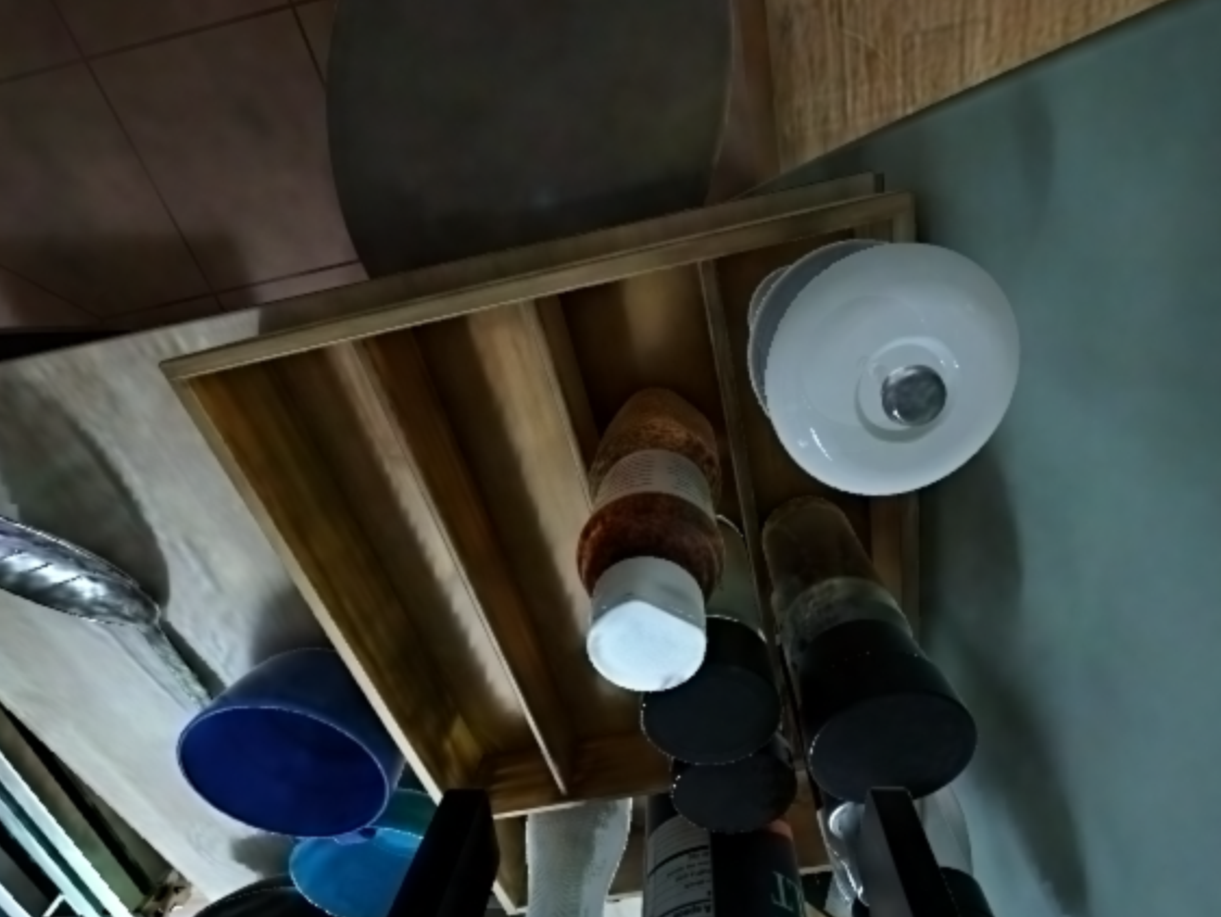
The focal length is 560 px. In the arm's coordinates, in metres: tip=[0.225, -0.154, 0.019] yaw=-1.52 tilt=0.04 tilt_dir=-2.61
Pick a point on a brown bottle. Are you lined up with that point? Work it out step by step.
Brown bottle: at (648, 446)
Spot straight below the gripper: (675, 627)
Offset right in the picture ≈ -0.008 m
Offset up in the picture ≈ 0.035 m
Picture right, in the arm's axes = (cos(yaw), sin(yaw)) = (cos(-1.52), sin(-1.52)) = (0.051, -0.999)
Picture up, in the arm's axes = (-sin(yaw), cos(yaw)) = (0.999, 0.051)
Move = offset right × picture right + offset up × picture up = -0.008 × (0.051, -0.999) + 0.035 × (0.999, 0.051) = (0.035, 0.010) m
Target = tip + move = (0.225, -0.154) + (0.035, 0.010) = (0.260, -0.144) m
Length of the move = √(0.035² + 0.010²) = 0.036 m
Lined up (within 0.02 m)? 0.036 ≥ 0.02, so no
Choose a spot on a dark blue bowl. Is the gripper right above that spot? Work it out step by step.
Dark blue bowl: at (285, 757)
Spot straight below the gripper: (675, 627)
Offset right in the picture ≈ -0.244 m
Offset up in the picture ≈ -0.190 m
Picture right, in the arm's axes = (cos(yaw), sin(yaw)) = (cos(-1.52), sin(-1.52)) = (0.051, -0.999)
Picture up, in the arm's axes = (-sin(yaw), cos(yaw)) = (0.999, 0.051)
Move = offset right × picture right + offset up × picture up = -0.244 × (0.051, -0.999) + (-0.190) × (0.999, 0.051) = (-0.202, 0.234) m
Target = tip + move = (0.225, -0.154) + (-0.202, 0.234) = (0.023, 0.080) m
Length of the move = √((-0.202)² + 0.234²) = 0.309 m
Lined up (within 0.02 m)? 0.309 ≥ 0.02, so no
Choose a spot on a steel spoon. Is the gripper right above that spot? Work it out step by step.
Steel spoon: at (127, 596)
Spot straight below the gripper: (675, 627)
Offset right in the picture ≈ -0.296 m
Offset up in the picture ≈ -0.074 m (measured in the arm's xy plane; from this camera angle, the point appears above the landing spot)
Picture right, in the arm's axes = (cos(yaw), sin(yaw)) = (cos(-1.52), sin(-1.52)) = (0.051, -0.999)
Picture up, in the arm's axes = (-sin(yaw), cos(yaw)) = (0.999, 0.051)
Move = offset right × picture right + offset up × picture up = -0.296 × (0.051, -0.999) + (-0.074) × (0.999, 0.051) = (-0.089, 0.292) m
Target = tip + move = (0.225, -0.154) + (-0.089, 0.292) = (0.136, 0.138) m
Length of the move = √((-0.089)² + 0.292²) = 0.305 m
Lined up (within 0.02 m)? 0.305 ≥ 0.02, so no
